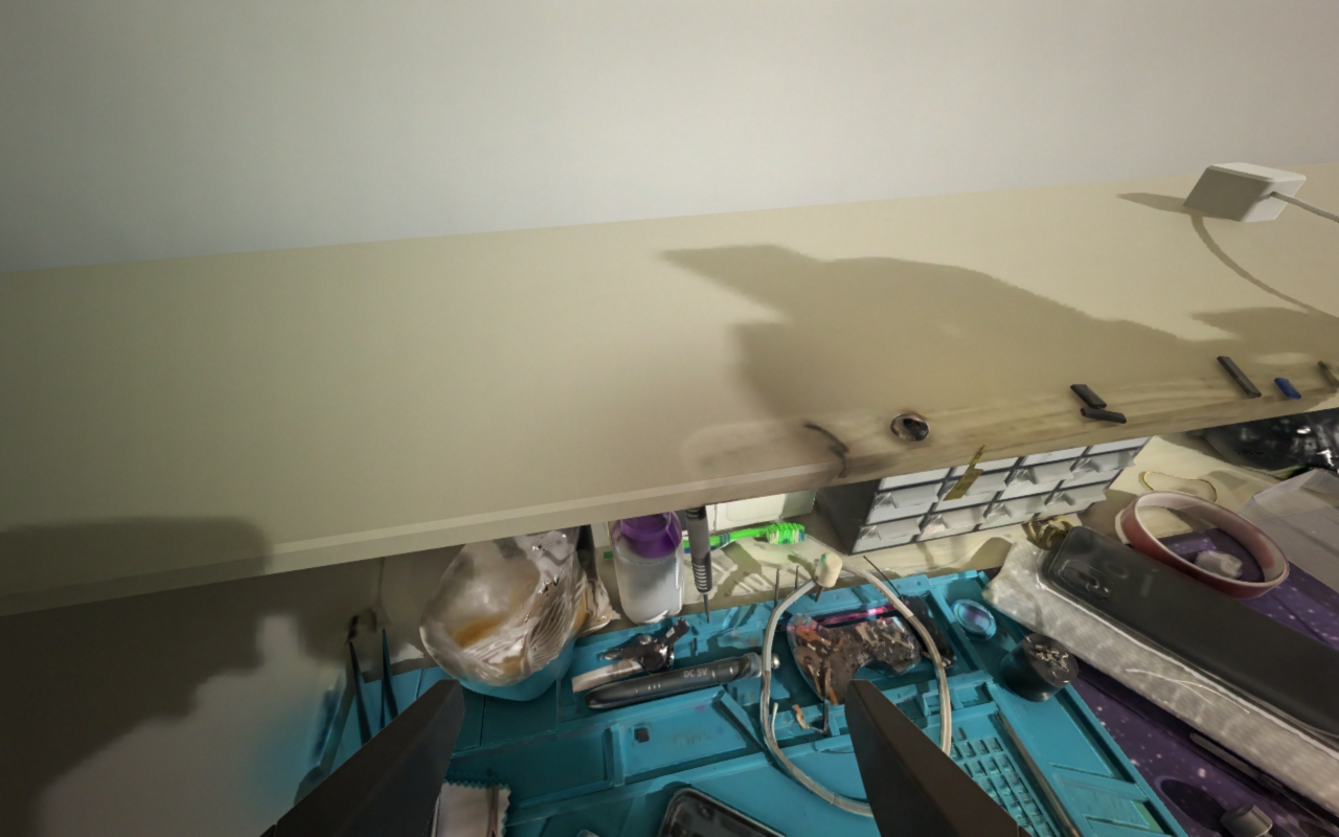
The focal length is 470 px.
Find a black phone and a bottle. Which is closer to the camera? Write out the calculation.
Black phone: at (1292, 688), depth ≈ 26.8 cm
Bottle: at (654, 604), depth ≈ 29.7 cm
Comparison: 26.8 < 29.7
Answer: black phone
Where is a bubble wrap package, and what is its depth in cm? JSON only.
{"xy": [1165, 688], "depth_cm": 26.9}
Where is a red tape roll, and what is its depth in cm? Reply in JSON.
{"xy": [1261, 549], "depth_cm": 34.4}
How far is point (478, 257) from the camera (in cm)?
31.2
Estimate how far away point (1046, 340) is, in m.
0.218
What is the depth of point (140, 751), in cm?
27.2
